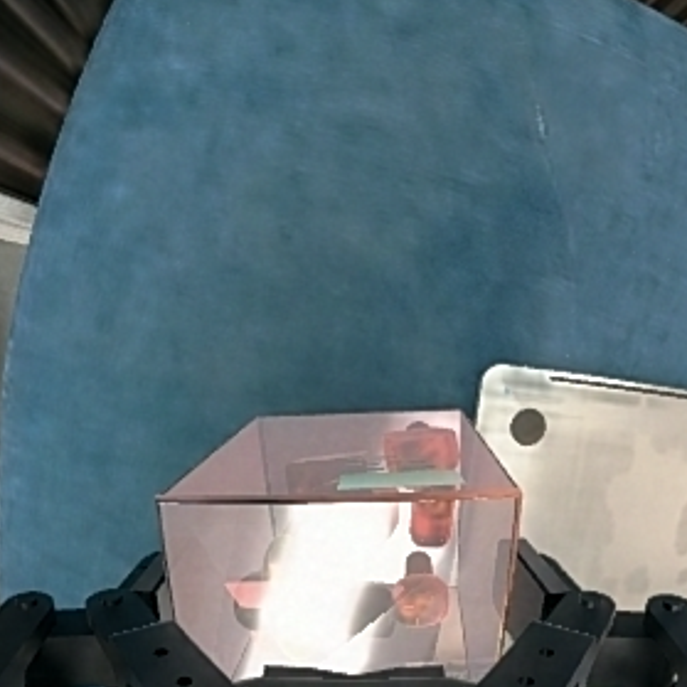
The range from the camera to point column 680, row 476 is 209 mm.
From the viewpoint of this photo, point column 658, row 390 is 211 mm away.
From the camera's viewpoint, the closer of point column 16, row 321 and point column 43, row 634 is point column 43, row 634.
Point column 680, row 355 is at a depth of 221 mm.
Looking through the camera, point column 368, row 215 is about 217 mm away.
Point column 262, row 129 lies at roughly 215 mm from the camera.
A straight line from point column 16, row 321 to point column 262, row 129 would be 146 mm long.
